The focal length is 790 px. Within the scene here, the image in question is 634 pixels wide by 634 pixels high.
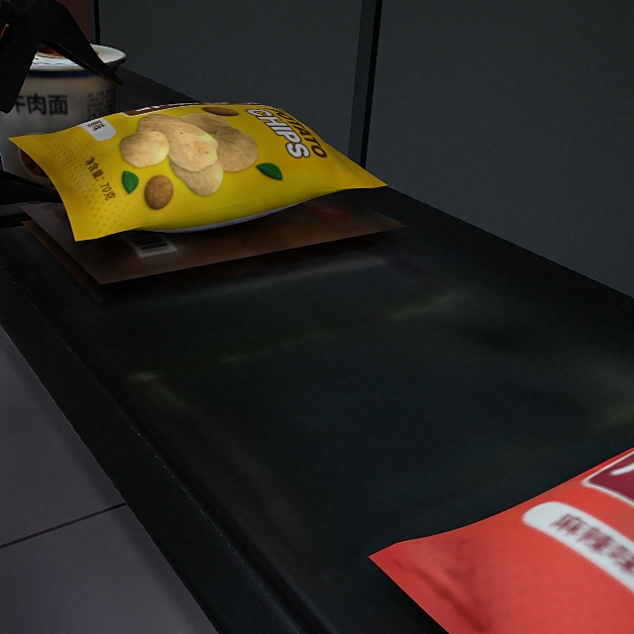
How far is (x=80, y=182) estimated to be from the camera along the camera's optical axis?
522 millimetres

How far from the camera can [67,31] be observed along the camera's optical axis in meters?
0.474

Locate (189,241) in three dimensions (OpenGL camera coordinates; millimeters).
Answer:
(-88, 53, -552)

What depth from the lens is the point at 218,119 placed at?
56.8 centimetres

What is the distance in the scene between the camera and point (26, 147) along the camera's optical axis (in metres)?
0.584

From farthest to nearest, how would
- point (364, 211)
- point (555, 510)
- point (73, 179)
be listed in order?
point (364, 211)
point (73, 179)
point (555, 510)

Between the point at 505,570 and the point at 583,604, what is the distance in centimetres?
2.7

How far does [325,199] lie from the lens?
676mm

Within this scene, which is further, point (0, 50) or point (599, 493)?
point (0, 50)

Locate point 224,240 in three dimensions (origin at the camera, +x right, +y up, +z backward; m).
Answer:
(-0.066, 0.054, -0.563)

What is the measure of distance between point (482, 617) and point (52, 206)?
47.5 cm

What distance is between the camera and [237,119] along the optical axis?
1.874 ft

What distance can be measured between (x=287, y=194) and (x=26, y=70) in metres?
0.187

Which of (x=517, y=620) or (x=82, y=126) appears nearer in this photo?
(x=517, y=620)

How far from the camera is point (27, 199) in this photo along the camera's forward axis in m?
0.505

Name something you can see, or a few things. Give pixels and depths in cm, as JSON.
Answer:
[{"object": "yellow chip bag", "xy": [95, 173], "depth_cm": 51.8}]

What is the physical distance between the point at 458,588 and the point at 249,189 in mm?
343

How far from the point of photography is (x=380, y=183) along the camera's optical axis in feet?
1.927
